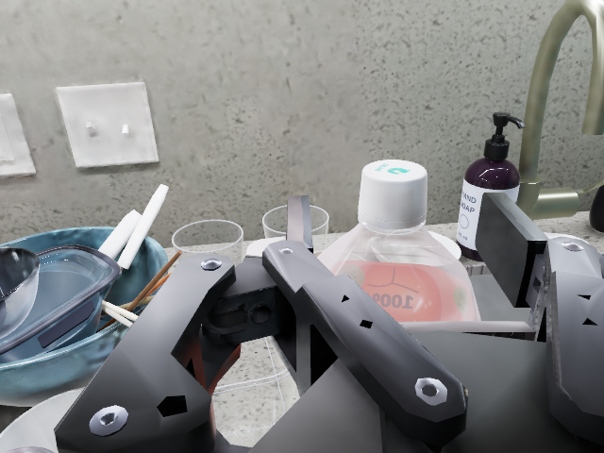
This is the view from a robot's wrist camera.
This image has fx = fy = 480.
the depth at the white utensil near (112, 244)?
592 mm
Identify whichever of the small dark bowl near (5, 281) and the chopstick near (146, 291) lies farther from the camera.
the small dark bowl
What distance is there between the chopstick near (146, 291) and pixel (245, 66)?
376 mm
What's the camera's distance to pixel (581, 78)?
755 mm
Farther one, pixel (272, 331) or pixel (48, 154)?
pixel (48, 154)
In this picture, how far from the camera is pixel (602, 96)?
564 mm
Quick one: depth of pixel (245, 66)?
675 mm
